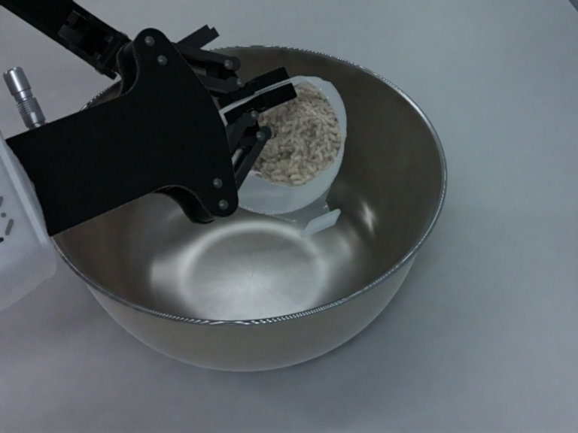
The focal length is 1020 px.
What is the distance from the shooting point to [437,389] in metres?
0.562

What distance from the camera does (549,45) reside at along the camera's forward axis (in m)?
0.782

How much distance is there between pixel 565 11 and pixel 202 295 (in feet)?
1.312

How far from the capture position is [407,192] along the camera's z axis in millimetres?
599

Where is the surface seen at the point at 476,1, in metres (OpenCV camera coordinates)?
(0.152, -0.175, 0.828)

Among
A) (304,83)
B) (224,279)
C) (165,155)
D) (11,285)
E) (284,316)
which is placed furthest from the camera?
(224,279)

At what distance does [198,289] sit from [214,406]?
3.17 inches

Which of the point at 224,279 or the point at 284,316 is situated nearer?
the point at 284,316

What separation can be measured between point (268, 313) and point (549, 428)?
6.68 inches

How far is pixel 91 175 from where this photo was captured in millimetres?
429

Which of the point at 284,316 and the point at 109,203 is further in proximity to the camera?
the point at 284,316

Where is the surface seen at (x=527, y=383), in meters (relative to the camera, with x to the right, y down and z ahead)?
(0.131, 0.092, 0.563)

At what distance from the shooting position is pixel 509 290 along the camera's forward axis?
610mm

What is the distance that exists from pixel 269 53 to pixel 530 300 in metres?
0.217

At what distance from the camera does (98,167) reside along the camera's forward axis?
0.432m

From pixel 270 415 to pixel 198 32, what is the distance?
0.212 meters

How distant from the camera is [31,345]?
23.46 inches

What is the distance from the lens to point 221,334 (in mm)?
492

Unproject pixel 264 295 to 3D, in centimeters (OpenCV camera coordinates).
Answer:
(-1.5, 4.7, 60.6)

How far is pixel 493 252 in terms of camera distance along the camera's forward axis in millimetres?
632

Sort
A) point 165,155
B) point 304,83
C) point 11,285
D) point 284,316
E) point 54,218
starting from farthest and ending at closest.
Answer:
point 304,83 > point 284,316 > point 165,155 > point 54,218 > point 11,285

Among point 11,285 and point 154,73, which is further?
point 154,73
